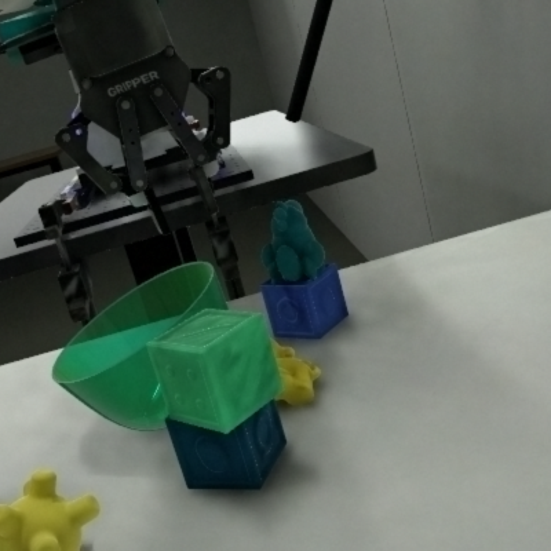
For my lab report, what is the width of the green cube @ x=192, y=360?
7.4 cm
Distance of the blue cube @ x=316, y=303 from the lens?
66.6 cm
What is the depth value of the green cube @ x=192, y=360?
42.8 cm
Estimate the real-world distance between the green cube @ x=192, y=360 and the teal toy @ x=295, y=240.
26.0 cm
